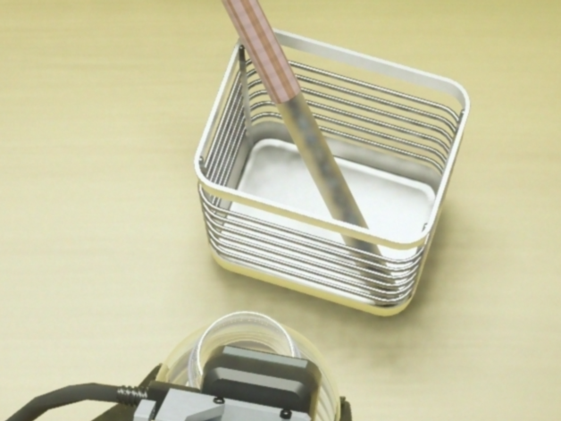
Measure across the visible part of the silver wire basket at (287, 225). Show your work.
True size ≈ 10.9 cm
Opposite edges: (202, 133), (442, 205)
Size in pixels = √((442 - 202)² + (205 - 133)²) = 251 px
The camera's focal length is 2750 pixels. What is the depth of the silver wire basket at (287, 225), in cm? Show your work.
Distance = focal length · true size / size in pixels = 2750 · 10.9 / 251 = 119.4 cm
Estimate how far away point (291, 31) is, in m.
1.314
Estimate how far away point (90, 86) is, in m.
1.304
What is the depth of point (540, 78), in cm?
130.3
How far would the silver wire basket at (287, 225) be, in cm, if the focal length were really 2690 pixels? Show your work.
Distance = focal length · true size / size in pixels = 2690 · 10.9 / 251 = 116.8 cm
